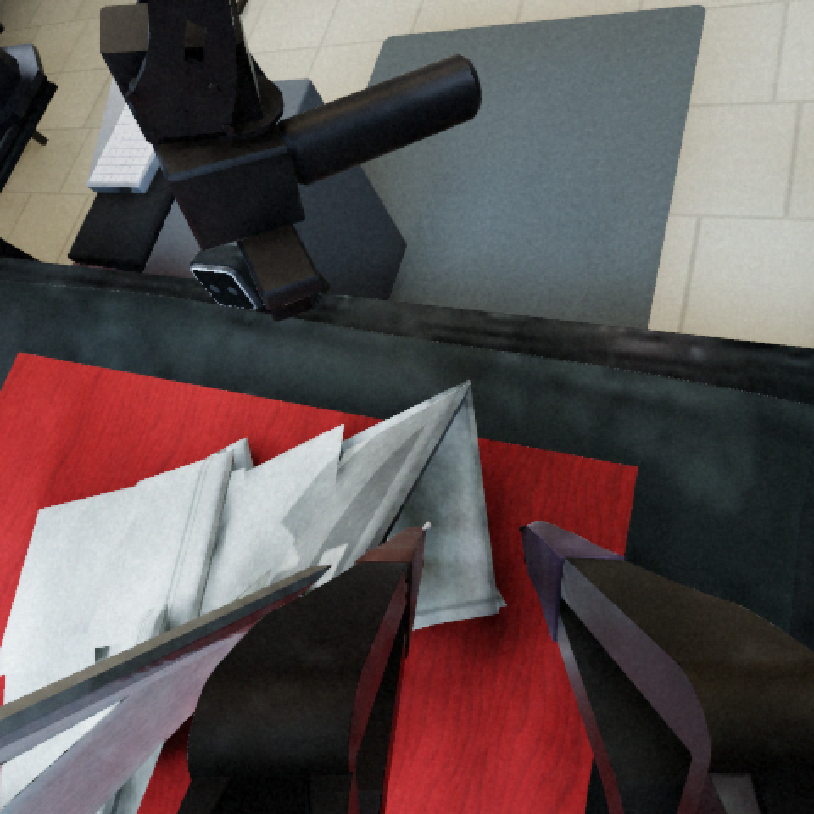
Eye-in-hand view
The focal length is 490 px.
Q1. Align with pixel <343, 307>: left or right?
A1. left

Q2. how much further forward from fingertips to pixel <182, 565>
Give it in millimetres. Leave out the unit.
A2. 61

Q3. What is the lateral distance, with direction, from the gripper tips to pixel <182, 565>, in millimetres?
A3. left 125

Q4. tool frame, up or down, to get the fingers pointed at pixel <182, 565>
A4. down

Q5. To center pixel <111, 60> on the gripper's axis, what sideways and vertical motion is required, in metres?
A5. left 0.120, up 0.132

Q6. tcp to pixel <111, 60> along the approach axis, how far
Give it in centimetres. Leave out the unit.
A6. 8.1

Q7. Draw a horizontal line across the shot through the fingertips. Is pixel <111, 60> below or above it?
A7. above

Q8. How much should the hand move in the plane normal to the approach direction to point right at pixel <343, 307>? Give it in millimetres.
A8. left 84, up 15

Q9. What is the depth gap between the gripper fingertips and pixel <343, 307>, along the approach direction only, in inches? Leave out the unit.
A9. 10.4

